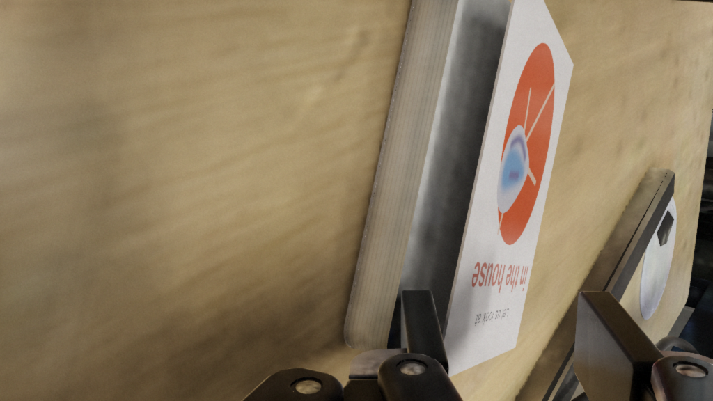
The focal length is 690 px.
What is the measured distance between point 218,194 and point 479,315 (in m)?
0.085

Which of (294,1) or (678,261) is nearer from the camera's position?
(294,1)

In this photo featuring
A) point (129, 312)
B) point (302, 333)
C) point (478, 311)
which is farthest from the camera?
point (478, 311)

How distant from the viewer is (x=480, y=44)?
0.595 feet

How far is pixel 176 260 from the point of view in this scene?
0.127 metres

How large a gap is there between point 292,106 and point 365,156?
31mm

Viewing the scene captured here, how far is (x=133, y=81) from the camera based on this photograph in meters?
0.114

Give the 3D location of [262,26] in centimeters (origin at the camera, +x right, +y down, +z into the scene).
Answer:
(-1.8, -3.4, 13.6)

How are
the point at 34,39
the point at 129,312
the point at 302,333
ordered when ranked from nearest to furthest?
the point at 34,39, the point at 129,312, the point at 302,333

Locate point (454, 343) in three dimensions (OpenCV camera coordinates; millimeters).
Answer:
(24, 35, 167)

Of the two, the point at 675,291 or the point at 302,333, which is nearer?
the point at 302,333

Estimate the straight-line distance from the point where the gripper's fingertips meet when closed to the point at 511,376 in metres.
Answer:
0.122

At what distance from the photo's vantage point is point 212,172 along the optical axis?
13.1 centimetres

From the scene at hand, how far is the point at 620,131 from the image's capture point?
35.2cm

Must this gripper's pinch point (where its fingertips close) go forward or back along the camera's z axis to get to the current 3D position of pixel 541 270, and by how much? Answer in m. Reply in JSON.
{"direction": "forward", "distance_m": 0.120}

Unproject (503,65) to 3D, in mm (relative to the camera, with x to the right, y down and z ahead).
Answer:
(34, -32, 162)

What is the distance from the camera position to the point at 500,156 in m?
0.174

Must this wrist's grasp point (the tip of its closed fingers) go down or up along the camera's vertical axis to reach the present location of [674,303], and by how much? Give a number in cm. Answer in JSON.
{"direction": "down", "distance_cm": 5.3}

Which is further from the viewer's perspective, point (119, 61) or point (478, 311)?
point (478, 311)

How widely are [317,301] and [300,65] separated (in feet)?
0.183

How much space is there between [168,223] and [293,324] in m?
0.046

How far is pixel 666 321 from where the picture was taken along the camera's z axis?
1.783 ft

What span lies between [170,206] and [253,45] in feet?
0.116

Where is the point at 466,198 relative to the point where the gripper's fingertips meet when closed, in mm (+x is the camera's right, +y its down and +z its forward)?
(-6, -31, 21)

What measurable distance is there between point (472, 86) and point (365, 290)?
6.0 centimetres

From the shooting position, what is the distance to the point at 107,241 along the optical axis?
115mm

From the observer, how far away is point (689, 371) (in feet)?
0.399
